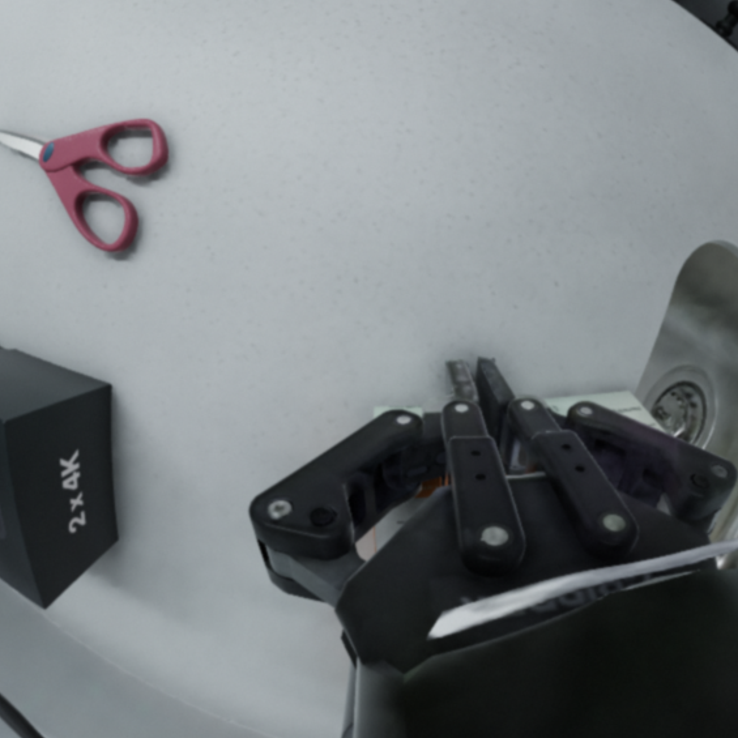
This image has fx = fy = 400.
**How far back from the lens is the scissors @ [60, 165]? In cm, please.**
15.7 cm

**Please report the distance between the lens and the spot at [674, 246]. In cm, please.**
15.6 cm

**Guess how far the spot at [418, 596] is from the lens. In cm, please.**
6.4 cm

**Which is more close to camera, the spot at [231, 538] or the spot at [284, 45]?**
the spot at [284, 45]

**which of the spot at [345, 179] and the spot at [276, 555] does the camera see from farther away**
the spot at [345, 179]

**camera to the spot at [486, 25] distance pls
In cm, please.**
14.2 cm

